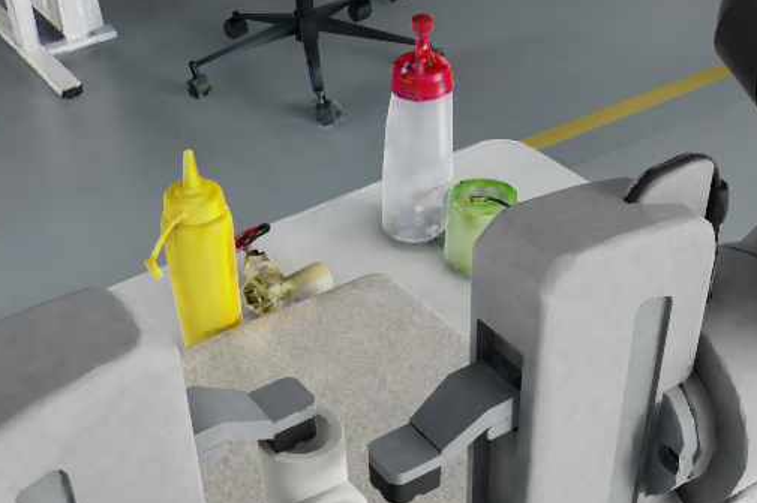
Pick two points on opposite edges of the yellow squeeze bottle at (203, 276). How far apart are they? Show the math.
Actual span ≈ 4.7 cm
Opposite edges: (171, 282), (236, 270)
Apparent span = √((236 - 171)² + (282 - 270)²) = 66 px
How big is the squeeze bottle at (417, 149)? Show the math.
Actual span ≈ 19.3 cm
Opposite edges: (416, 242), (420, 13)
Apparent span = √((420 - 416)² + (242 - 13)²) = 229 px
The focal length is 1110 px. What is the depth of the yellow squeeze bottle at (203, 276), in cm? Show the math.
Depth = focal length · actual span / apparent span = 1110 · 4.7 / 66 = 79.0 cm
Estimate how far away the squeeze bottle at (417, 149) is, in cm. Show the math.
Depth = focal length · actual span / apparent span = 1110 · 19.3 / 229 = 93.6 cm
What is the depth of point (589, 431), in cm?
36.8
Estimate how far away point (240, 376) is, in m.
0.76
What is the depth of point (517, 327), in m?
0.33
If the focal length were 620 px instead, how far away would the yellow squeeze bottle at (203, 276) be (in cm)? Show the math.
Depth = focal length · actual span / apparent span = 620 · 4.7 / 66 = 44.2 cm
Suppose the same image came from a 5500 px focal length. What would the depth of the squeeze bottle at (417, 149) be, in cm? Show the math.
Depth = focal length · actual span / apparent span = 5500 · 19.3 / 229 = 463.5 cm
